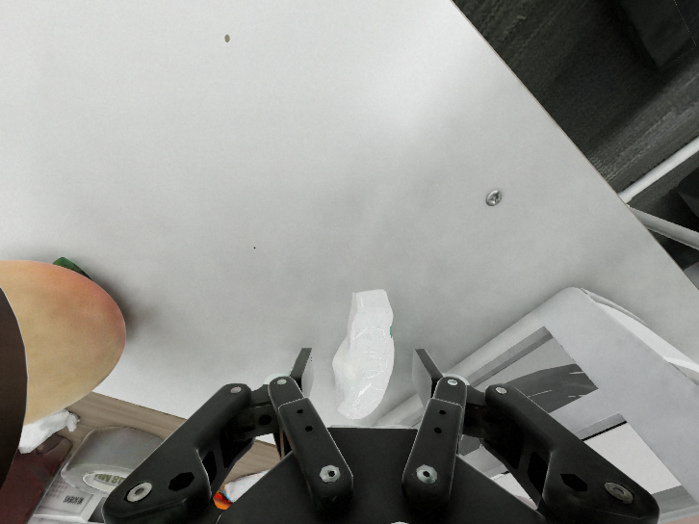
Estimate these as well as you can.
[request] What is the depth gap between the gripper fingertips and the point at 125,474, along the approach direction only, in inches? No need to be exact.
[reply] 5 inches
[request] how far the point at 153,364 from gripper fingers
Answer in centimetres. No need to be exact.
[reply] 14 centimetres
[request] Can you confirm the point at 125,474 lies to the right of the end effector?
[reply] no
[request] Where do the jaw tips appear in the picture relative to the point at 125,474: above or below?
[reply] above
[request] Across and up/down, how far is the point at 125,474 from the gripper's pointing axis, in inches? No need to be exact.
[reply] 12 inches to the left, 9 inches down
